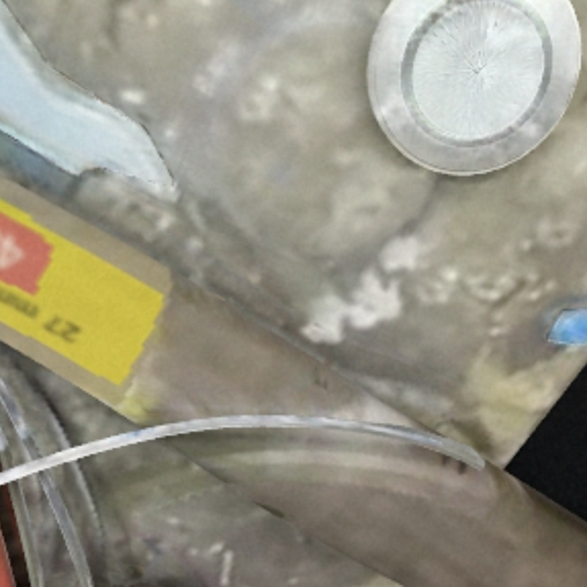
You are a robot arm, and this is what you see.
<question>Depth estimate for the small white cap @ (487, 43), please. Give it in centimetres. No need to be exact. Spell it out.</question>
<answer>fourteen centimetres</answer>
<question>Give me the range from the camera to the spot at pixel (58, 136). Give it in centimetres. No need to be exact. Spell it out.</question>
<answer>fifteen centimetres</answer>
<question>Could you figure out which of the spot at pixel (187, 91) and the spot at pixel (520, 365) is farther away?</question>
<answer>the spot at pixel (520, 365)</answer>
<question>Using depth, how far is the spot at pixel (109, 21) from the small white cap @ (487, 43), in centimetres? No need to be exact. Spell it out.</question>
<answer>seven centimetres</answer>
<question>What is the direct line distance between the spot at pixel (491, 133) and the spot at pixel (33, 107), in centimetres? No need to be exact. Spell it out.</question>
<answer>nine centimetres</answer>
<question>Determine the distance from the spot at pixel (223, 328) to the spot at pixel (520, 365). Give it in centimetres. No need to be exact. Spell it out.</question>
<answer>seven centimetres</answer>
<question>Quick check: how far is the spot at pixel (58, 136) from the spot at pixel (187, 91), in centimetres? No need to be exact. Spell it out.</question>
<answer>three centimetres</answer>
